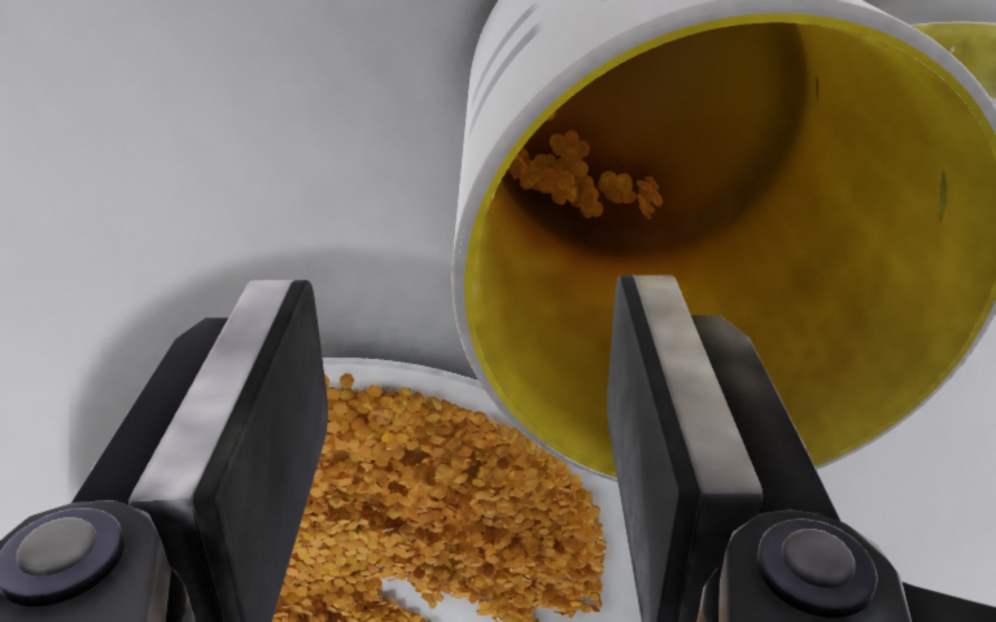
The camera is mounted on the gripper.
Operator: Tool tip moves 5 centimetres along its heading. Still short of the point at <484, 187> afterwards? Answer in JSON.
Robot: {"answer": false}
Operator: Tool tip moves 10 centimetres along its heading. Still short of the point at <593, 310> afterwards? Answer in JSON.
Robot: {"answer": false}
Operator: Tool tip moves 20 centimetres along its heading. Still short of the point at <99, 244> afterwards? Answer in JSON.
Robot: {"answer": false}
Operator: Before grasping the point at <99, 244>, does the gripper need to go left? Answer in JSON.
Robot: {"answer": true}
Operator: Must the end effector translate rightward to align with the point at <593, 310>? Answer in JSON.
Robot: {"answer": true}
